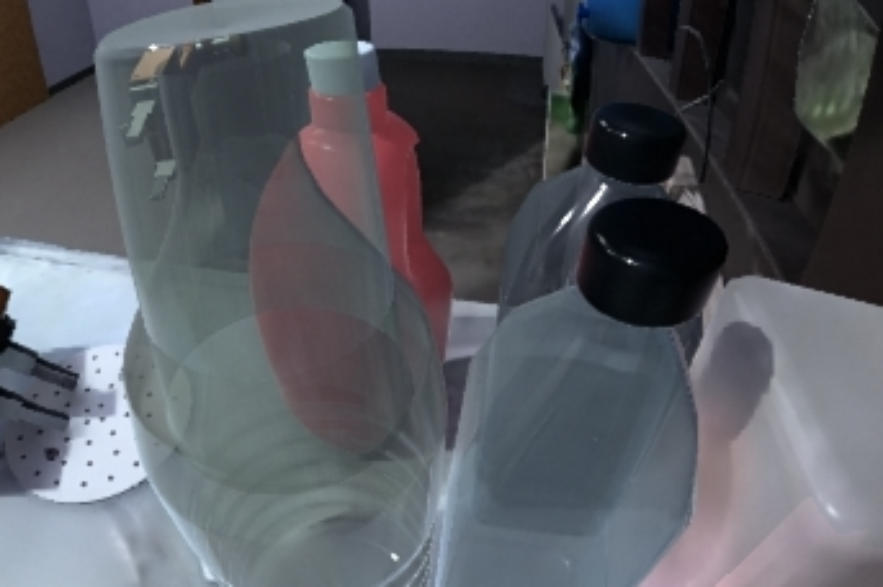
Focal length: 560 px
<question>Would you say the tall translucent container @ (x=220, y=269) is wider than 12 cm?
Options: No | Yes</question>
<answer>No</answer>
